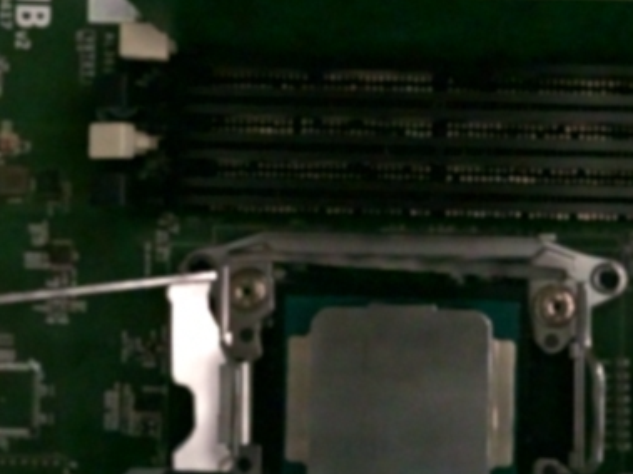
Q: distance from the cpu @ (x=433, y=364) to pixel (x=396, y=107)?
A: approximately 58mm
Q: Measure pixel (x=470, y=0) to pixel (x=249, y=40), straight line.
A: approximately 50mm
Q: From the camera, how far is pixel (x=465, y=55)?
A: approximately 114mm
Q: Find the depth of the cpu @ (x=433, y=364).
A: approximately 121mm
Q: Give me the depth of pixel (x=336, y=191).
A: approximately 129mm
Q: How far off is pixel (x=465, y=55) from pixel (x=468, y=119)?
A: approximately 14mm
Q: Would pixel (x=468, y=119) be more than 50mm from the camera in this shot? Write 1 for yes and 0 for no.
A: 1
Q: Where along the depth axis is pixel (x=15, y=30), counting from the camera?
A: approximately 142mm
